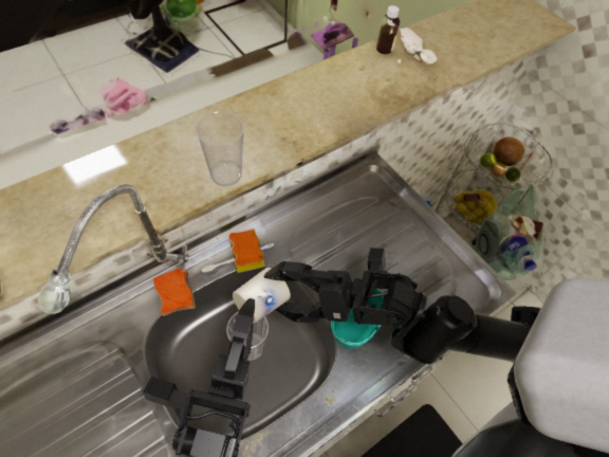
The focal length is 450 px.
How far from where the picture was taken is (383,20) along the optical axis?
115.5cm

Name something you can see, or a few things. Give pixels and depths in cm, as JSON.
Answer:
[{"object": "orange sponge", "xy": [250, 244], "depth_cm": 108.9}, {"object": "brown medicine bottle", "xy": [391, 32], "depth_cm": 116.4}, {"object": "tap", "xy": [58, 290], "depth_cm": 64.5}]

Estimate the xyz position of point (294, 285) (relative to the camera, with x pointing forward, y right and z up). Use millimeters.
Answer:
(1088, -23, -136)

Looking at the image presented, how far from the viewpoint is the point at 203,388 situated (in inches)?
40.79

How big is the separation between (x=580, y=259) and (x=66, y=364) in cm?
174.6

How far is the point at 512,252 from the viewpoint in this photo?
59.27 inches

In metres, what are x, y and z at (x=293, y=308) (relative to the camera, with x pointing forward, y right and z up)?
(0.901, -0.021, -0.158)

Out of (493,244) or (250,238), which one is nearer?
(250,238)

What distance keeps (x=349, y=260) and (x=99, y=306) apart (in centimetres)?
57.8

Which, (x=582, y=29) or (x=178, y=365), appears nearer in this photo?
(x=178, y=365)

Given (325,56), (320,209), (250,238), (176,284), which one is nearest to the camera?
(176,284)

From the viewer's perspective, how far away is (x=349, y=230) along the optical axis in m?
1.163

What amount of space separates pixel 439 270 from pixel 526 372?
75.4 centimetres

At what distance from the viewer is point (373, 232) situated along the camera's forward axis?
1.163 meters

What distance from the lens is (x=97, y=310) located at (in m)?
1.010

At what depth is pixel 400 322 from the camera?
0.769 m

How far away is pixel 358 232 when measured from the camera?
3.808 ft

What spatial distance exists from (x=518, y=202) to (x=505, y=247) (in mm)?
181
